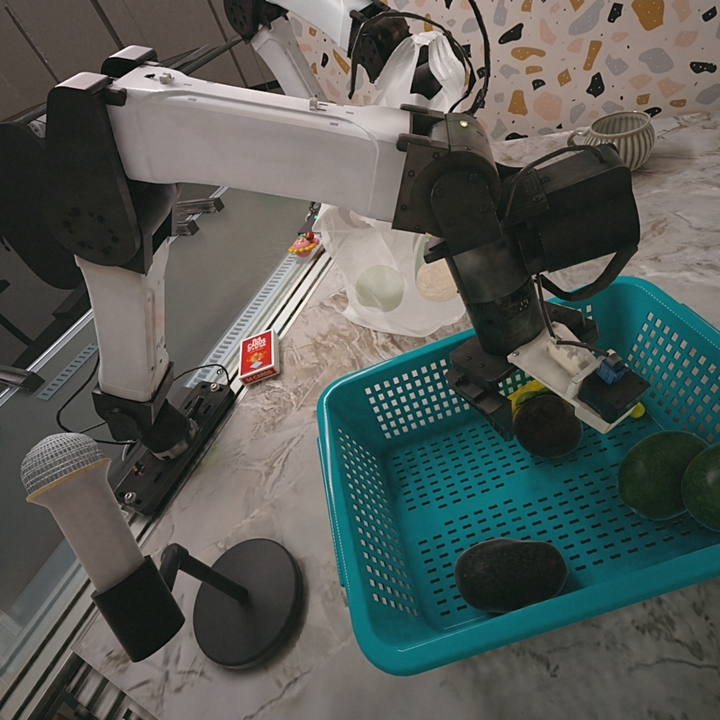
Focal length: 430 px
Q: Tell me how far into the scene the black avocado seen at (x=508, y=576) sits, measured from the camera.
A: 12.8 in
Q: Tell me how far into the scene the red card box seen at (x=258, y=350) sits, measured from the camera.
A: 26.5 in
Q: Tell me how far into the scene the surface at (x=693, y=598) sits, measured from the camera.
A: 13.0 in
Q: Tell me how far into the scene the dark purple mangosteen seen at (x=555, y=419) sits, measured from the camera.
A: 15.7 in
Q: Tell me how far into the scene the black microphone stand seen at (x=237, y=626) sits, measured from the camera.
A: 15.8 in
Q: Tell me how far into the scene the turquoise plastic basket seen at (x=417, y=649) sits, measured from the camera.
A: 10.7 in
Q: Going by depth from the camera, is the surface at (x=352, y=512) the nearer one relative to the surface at (x=229, y=88)?
A: No
